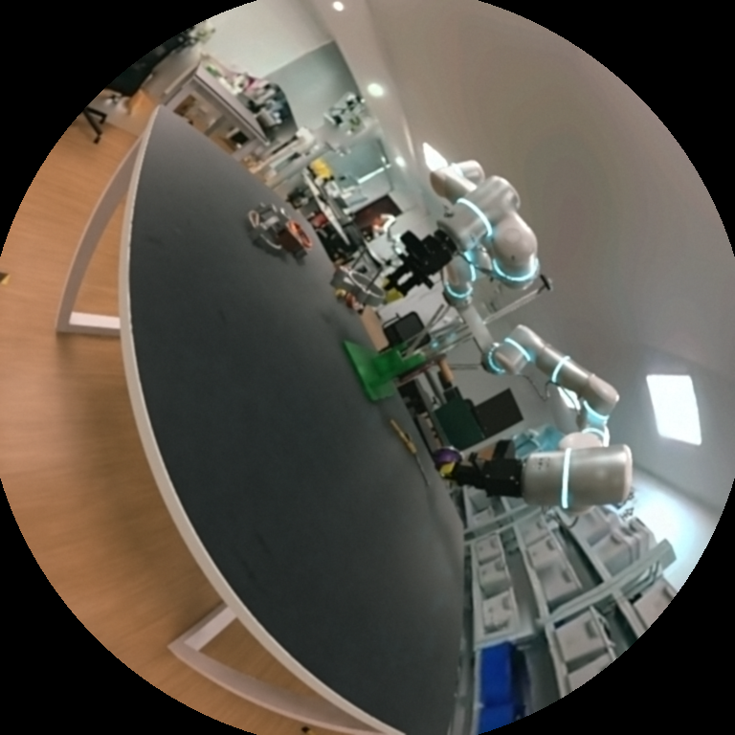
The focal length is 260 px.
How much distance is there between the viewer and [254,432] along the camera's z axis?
8.41 inches

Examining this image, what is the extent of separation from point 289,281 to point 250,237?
0.110 metres

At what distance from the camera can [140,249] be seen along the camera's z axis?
0.160m

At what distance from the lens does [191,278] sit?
21.9 cm

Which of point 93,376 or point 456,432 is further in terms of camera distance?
point 456,432

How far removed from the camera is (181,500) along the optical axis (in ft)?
0.396

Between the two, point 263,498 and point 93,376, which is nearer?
point 263,498

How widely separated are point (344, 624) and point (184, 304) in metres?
0.327

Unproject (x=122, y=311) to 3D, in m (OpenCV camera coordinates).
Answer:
(-0.200, -0.046, 0.146)

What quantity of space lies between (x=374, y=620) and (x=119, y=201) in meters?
0.863

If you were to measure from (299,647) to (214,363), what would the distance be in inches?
9.68

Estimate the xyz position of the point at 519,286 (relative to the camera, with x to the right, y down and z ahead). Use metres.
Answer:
(0.356, -0.190, 0.531)

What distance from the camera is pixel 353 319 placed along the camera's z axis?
747 millimetres

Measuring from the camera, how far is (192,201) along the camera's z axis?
10.25 inches

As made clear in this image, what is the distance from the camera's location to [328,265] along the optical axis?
80.9cm

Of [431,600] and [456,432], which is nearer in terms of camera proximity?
[431,600]

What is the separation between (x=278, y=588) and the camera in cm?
13.9
